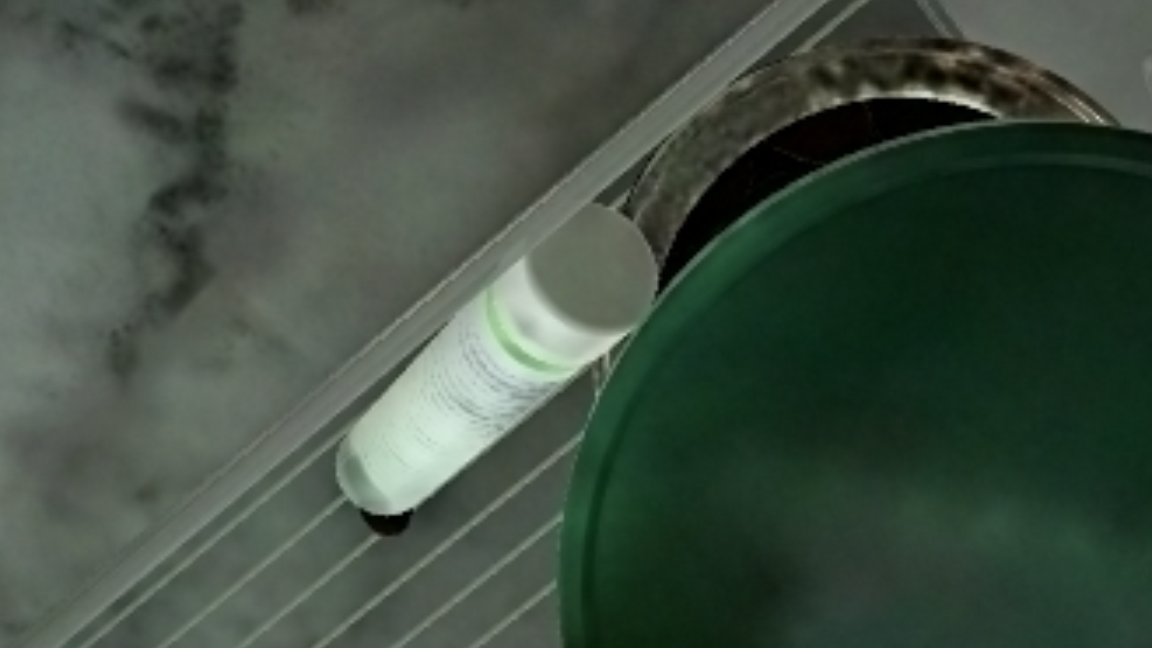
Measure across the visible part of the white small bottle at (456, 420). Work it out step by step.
Real size ≈ 1.8 cm
Endpoints: (410, 364), (482, 451)
Size in the image = √((482 − 410)² + (451 − 364)²) = 113 px
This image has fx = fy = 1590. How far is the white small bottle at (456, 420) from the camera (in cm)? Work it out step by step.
Distance = focal length × real size ÷ size in the image = 1590 × 1.8 ÷ 113 = 25.3 cm
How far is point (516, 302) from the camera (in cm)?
20.7
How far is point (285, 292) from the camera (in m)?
0.296
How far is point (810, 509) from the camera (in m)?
0.148
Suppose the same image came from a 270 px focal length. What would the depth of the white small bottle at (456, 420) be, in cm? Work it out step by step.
Distance = focal length × real size ÷ size in the image = 270 × 1.8 ÷ 113 = 4.3 cm
